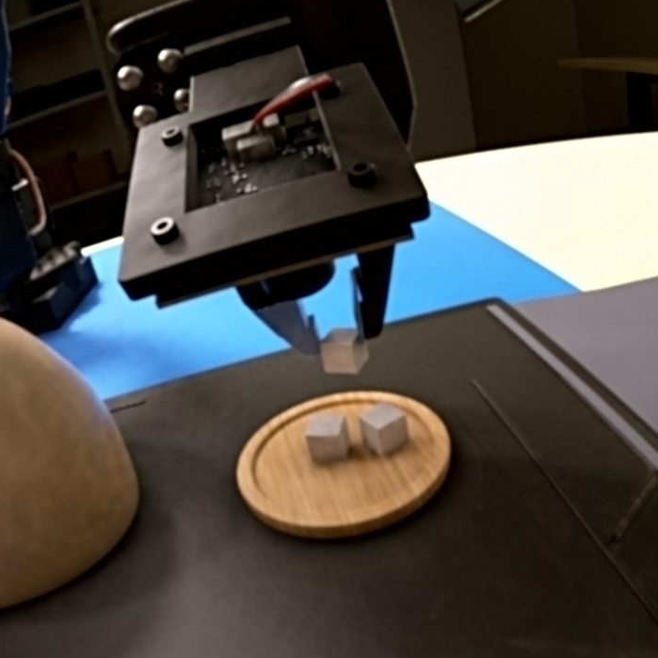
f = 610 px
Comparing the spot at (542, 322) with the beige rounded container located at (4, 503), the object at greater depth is the spot at (542, 322).
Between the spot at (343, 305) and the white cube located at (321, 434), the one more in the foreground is the white cube located at (321, 434).
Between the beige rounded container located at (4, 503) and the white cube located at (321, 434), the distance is 8.7cm.
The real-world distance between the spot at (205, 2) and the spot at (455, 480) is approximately 13.4cm.
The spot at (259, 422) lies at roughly 20.2cm from the camera.
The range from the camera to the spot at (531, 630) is 11.1cm.
